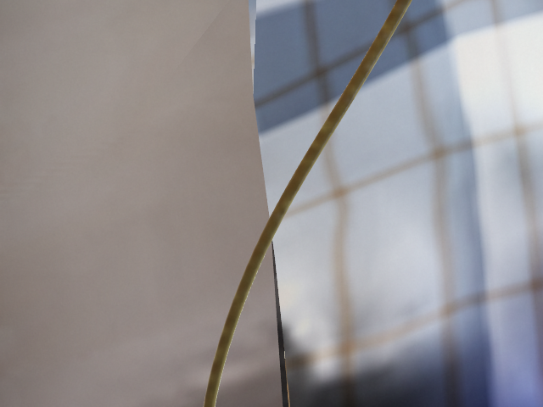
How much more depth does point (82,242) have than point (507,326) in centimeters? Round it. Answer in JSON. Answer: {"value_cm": 34}
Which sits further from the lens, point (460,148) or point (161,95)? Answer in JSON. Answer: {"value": "point (161,95)"}
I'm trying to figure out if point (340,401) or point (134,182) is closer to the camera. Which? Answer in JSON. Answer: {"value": "point (340,401)"}
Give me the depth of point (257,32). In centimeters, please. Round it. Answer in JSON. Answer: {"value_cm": 171}
